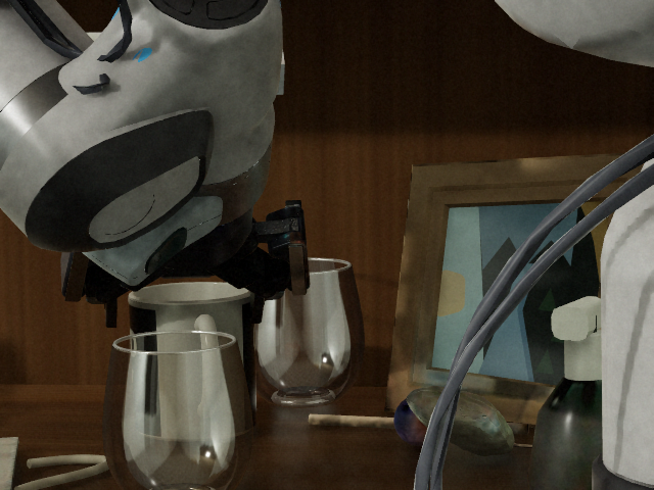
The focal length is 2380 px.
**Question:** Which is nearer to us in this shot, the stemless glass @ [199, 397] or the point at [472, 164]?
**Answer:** The stemless glass @ [199, 397]

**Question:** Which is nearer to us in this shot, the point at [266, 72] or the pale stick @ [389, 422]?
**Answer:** The point at [266, 72]

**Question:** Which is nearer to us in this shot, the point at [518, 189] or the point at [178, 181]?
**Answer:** The point at [178, 181]

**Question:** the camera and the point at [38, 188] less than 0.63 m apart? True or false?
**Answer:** False

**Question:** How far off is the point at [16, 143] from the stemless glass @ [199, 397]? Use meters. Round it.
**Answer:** 0.2 m

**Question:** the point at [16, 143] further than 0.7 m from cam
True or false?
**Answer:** True

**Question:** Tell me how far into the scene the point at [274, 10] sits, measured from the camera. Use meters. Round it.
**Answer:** 1.2 m

